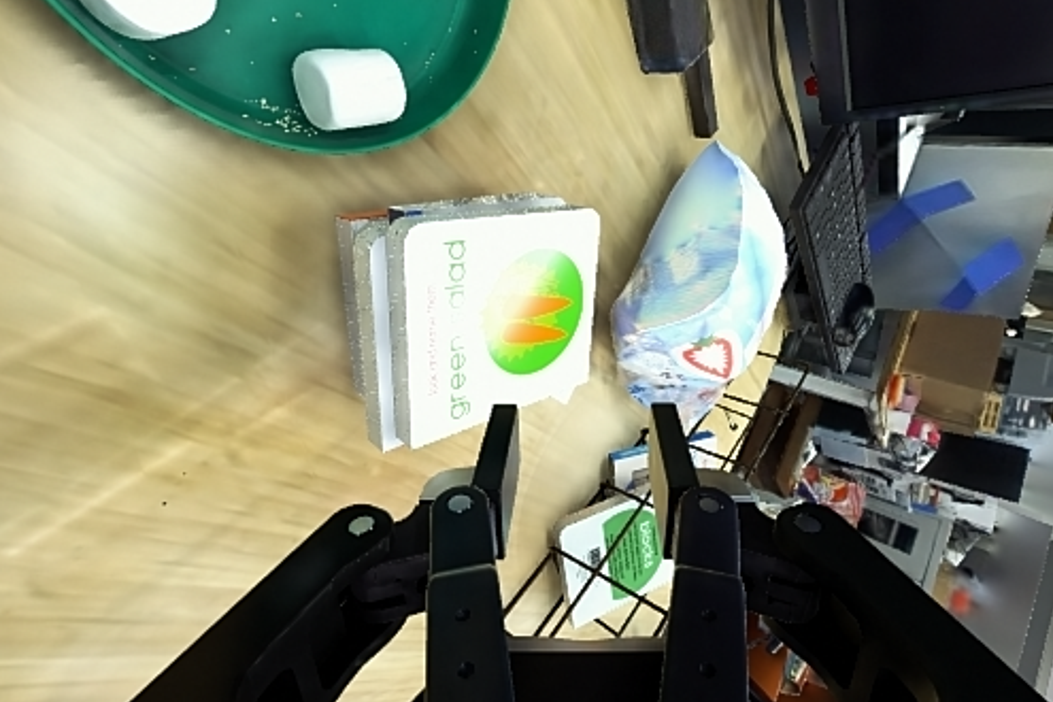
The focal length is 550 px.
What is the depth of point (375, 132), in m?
0.227
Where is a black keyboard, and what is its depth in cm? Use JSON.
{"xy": [826, 196], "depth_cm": 54.7}
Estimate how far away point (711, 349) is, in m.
0.363
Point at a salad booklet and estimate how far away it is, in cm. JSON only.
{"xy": [458, 290], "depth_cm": 21.2}
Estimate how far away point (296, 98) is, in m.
0.210
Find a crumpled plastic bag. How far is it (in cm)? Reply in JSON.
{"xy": [711, 337], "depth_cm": 35.4}
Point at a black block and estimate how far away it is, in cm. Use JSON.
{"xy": [675, 35], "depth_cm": 35.0}
